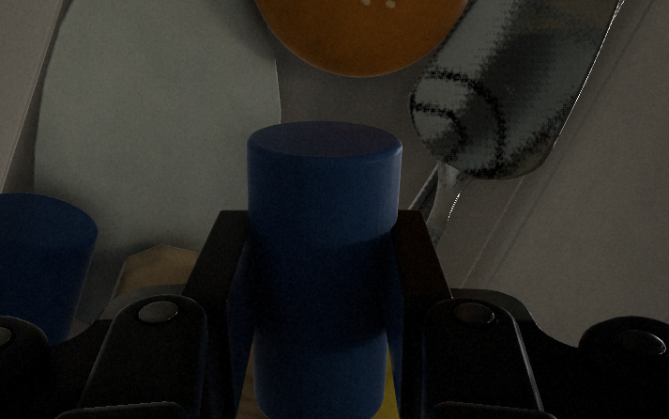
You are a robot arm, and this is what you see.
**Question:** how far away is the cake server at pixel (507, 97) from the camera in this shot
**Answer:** Roughly 16.5 cm.

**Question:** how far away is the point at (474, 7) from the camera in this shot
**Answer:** Roughly 15.5 cm.

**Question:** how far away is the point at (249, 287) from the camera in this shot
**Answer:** Roughly 10.4 cm.

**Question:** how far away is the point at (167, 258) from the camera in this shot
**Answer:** Roughly 15.9 cm.

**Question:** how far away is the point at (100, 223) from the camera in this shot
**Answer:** Roughly 16.2 cm.

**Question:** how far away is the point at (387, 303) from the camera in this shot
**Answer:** Roughly 11.0 cm.

